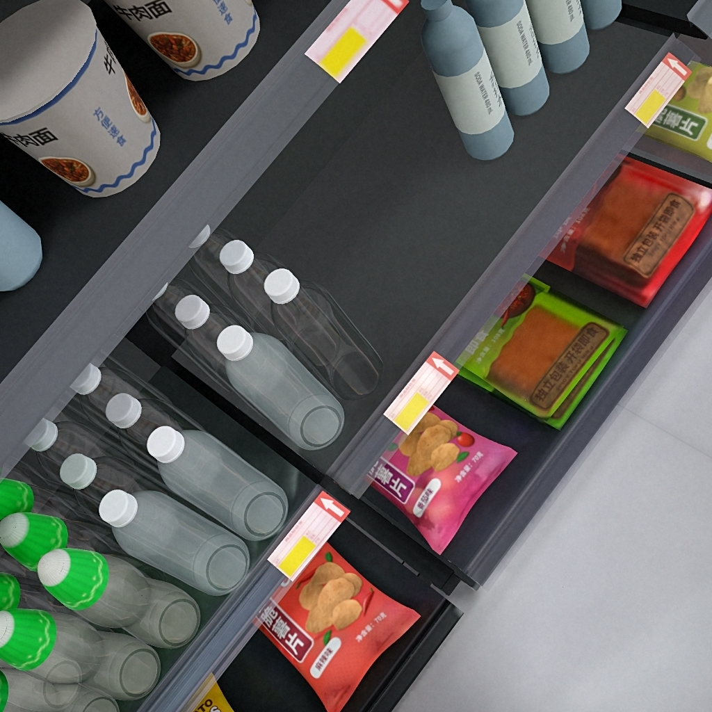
the green-labeled bottle at x=112, y=603 z-depth (millimetres):
885
point x=122, y=39 z-depth (millimetres):
874
the clear bottle at x=226, y=501 z-depth (millimetres):
943
point x=170, y=170 z-depth (millimetres):
766
point x=318, y=662 z-depth (millimetres):
1247
point x=78, y=190 z-depth (millimetres):
785
point x=431, y=532 camera distance (millimetres):
1286
viewer distance to point x=281, y=442 (millimetres):
1127
